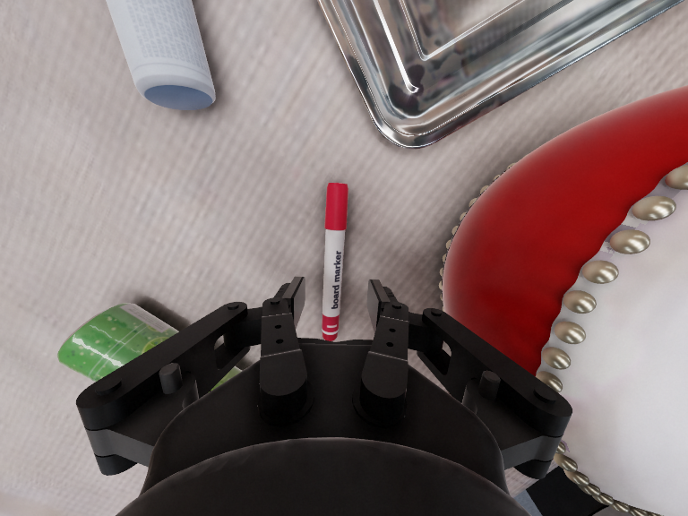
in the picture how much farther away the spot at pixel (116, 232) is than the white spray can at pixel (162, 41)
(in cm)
6.8 centimeters
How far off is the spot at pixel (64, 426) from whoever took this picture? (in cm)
24.6 centimeters
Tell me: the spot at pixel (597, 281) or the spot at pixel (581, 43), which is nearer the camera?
the spot at pixel (597, 281)
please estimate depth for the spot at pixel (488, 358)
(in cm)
7.8 centimeters
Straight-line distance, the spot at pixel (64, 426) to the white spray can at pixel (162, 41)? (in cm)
39.7 centimeters
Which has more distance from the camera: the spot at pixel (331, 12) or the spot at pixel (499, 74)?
the spot at pixel (499, 74)
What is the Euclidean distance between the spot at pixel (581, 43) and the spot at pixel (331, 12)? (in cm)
17.0 centimeters
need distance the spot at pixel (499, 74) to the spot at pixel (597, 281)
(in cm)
16.6 centimeters
